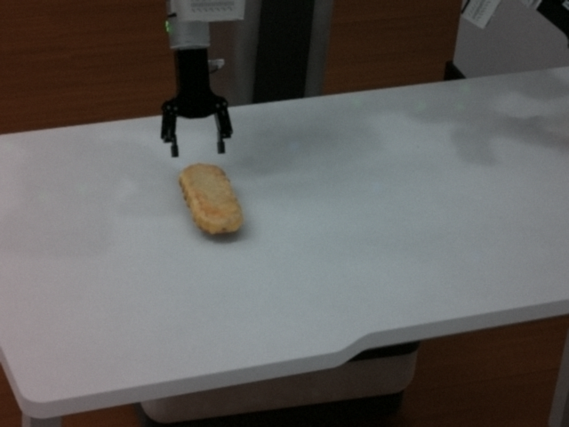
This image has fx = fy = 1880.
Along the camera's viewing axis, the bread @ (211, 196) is 8.3 ft out.
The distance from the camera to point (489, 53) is 13.8 ft.
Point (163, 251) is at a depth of 8.1 ft.
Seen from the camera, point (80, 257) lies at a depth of 8.0 ft.
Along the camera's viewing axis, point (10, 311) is 7.7 ft out.
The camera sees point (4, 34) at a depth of 14.7 ft.
